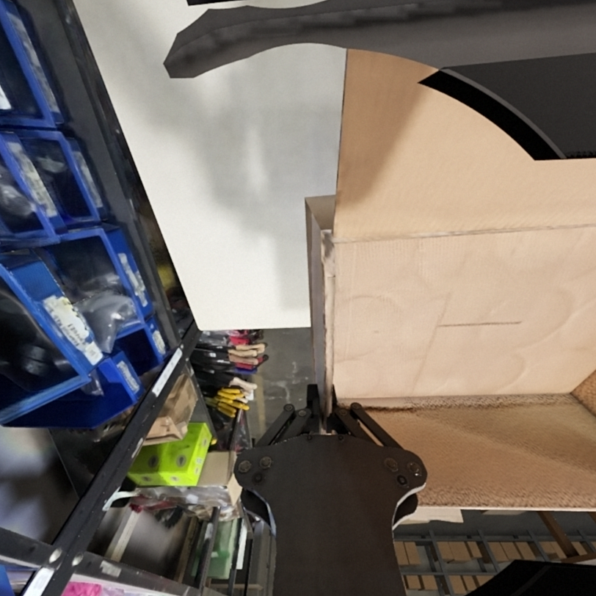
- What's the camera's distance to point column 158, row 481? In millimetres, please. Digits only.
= 769
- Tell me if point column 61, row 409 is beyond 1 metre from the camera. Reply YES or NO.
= NO.
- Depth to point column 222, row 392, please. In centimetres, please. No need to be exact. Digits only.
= 137
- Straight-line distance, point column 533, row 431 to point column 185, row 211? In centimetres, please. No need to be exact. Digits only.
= 65
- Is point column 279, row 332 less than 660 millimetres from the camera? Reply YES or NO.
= NO.
